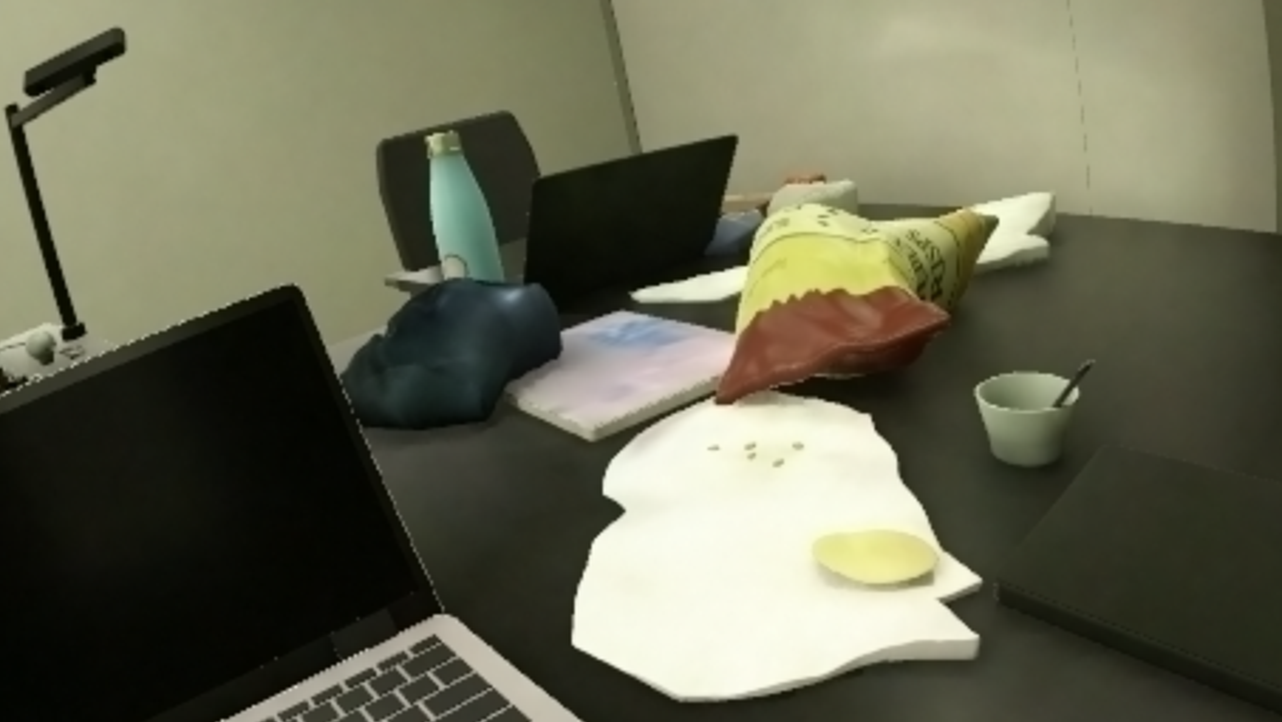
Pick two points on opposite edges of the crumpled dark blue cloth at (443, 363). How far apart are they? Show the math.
Real size ≈ 20.6 cm
Edges: (371, 427), (535, 283)
Apparent size = √((535 − 371)² + (427 − 283)²) = 218 px
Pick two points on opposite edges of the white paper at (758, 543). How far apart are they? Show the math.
Real size ≈ 19.7 cm
Edges: (586, 569), (925, 518)
Apparent size = √((925 − 586)² + (569 − 518)²) = 343 px
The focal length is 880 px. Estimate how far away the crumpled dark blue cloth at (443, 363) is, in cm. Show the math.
Distance = focal length × real size / apparent size = 880 × 20.6 / 218 = 83.2 cm
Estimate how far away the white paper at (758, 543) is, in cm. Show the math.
Distance = focal length × real size / apparent size = 880 × 19.7 / 343 = 50.5 cm
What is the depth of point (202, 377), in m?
0.467
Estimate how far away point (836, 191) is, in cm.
120.0
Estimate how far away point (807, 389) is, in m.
0.699
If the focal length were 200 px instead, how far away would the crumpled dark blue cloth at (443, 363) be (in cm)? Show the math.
Distance = focal length × real size / apparent size = 200 × 20.6 / 218 = 18.9 cm
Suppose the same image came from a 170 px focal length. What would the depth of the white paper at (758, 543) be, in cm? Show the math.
Distance = focal length × real size / apparent size = 170 × 19.7 / 343 = 9.8 cm
